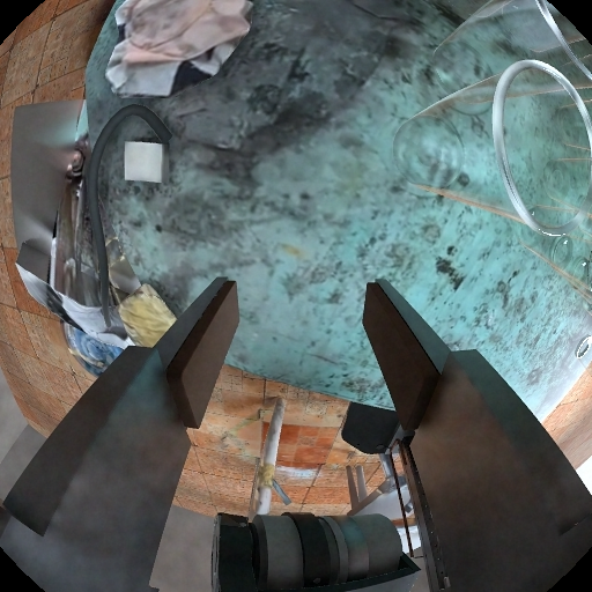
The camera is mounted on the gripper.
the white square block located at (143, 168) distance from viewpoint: 178 millimetres
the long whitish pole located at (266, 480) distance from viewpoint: 732 millimetres
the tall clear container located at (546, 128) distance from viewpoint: 78 millimetres
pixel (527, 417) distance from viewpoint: 23 millimetres
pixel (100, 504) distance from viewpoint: 18 millimetres
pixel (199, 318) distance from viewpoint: 58 millimetres
